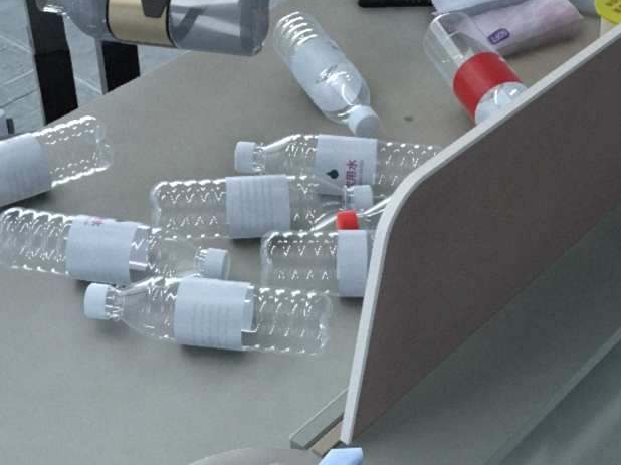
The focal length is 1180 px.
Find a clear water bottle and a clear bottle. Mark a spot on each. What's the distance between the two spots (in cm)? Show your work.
Clear water bottle: at (333, 79), depth: about 125.5 cm
Clear bottle: at (468, 50), depth: about 129.5 cm
Difference across the image: about 15.3 cm
Depth difference = 129.5 - 125.5 = 4.0 cm
Distance = sqrt(difference across the image^2 + depth difference^2) = sqrt(15.3^2 + 4.0^2) = 15.8 cm
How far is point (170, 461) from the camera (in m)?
0.940
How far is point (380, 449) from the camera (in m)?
0.791
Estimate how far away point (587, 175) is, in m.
0.901
